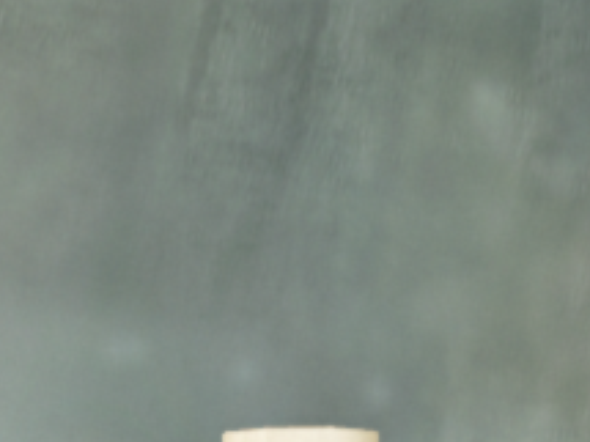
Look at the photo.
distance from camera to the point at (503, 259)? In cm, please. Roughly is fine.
22 centimeters
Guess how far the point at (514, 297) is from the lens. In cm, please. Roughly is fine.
22 centimeters
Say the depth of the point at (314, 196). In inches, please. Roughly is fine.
9 inches
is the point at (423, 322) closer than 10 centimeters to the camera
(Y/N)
N
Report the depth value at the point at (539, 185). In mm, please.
226 millimeters
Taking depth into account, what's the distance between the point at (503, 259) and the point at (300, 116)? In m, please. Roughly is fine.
0.04 meters
